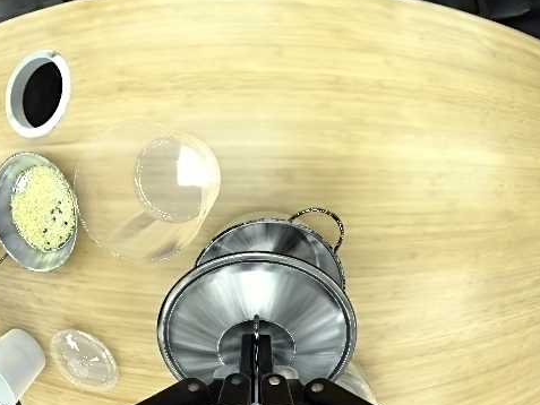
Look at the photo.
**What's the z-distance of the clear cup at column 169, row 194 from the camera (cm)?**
26.3 centimetres.

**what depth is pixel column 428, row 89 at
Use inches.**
10.5 inches.

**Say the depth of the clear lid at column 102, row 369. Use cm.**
29.3 centimetres.

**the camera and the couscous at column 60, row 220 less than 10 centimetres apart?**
No.

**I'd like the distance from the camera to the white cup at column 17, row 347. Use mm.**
256 millimetres.

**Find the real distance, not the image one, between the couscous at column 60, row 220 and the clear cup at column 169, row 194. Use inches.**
4.8 inches.

